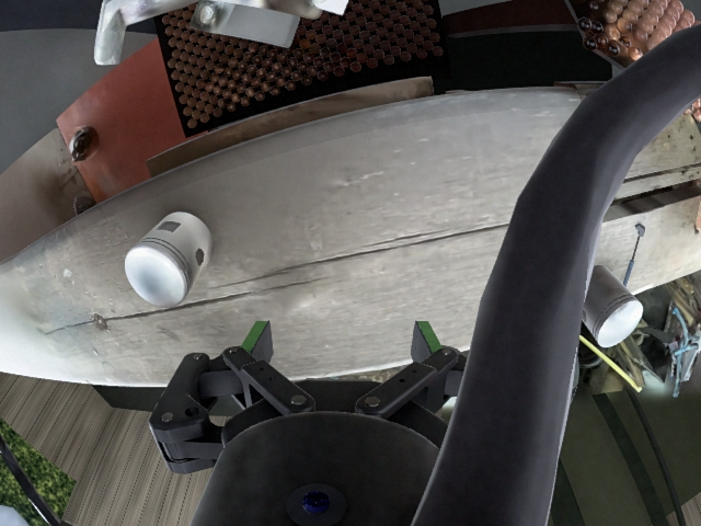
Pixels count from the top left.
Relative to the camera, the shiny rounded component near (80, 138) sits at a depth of 68 cm.
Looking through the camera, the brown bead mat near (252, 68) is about 47 cm away.
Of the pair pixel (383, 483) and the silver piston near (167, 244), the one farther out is the silver piston near (167, 244).
